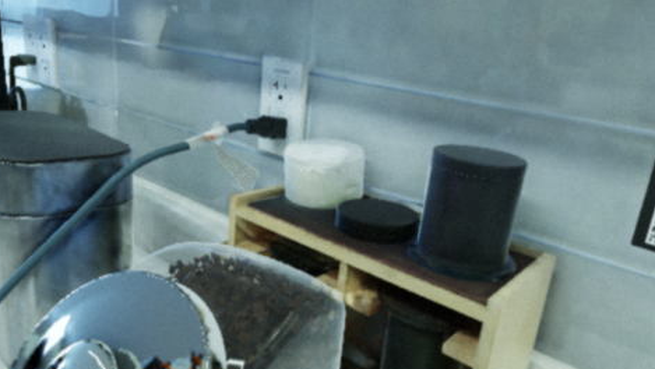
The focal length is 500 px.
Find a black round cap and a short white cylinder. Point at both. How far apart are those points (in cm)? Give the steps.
Black round cap: pixel (397, 228), depth: about 39.3 cm
Short white cylinder: pixel (321, 186), depth: about 44.8 cm
Difference in the image plane: about 7.3 cm
Depth difference = 44.8 - 39.3 = 5.5 cm
Total distance = sqrt(difference in the image plane^2 + depth difference^2) = sqrt(7.3^2 + 5.5^2) = 9.1 cm
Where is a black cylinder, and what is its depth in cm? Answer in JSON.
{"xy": [481, 200], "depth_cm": 33.9}
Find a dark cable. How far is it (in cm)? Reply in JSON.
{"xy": [275, 125], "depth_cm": 54.9}
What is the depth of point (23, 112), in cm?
59.4
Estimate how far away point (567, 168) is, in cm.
39.8
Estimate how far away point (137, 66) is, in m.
0.729
